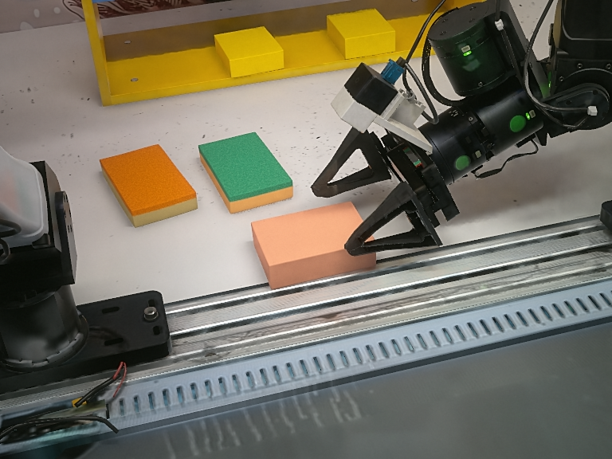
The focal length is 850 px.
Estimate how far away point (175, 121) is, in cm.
102.0
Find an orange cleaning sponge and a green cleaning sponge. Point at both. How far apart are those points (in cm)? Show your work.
Orange cleaning sponge: pixel (135, 187), depth: about 86.6 cm
Green cleaning sponge: pixel (245, 170), depth: about 88.2 cm
Difference across the image: about 11.2 cm
Depth difference = 88.2 - 86.6 = 1.6 cm
Total distance = sqrt(difference across the image^2 + depth difference^2) = sqrt(11.2^2 + 1.6^2) = 11.3 cm
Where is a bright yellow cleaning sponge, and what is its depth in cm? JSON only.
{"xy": [369, 41], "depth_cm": 109.7}
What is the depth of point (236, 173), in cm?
87.8
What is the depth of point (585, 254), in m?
0.769
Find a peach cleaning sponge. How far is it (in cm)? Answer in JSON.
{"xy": [281, 238], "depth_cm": 76.7}
